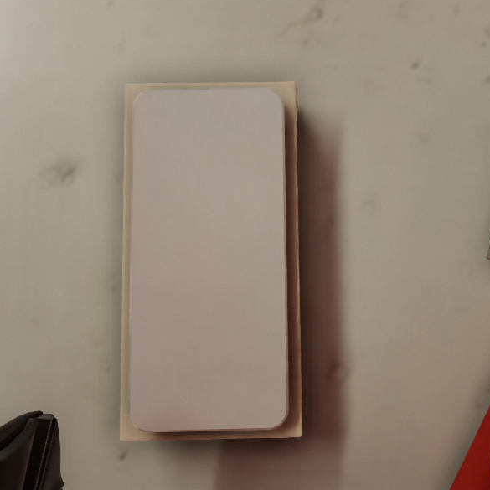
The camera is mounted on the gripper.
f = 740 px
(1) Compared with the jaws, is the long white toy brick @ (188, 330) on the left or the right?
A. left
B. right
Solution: A. left
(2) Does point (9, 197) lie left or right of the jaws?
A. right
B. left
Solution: B. left
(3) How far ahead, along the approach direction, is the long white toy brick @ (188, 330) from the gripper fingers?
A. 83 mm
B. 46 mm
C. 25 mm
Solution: C. 25 mm
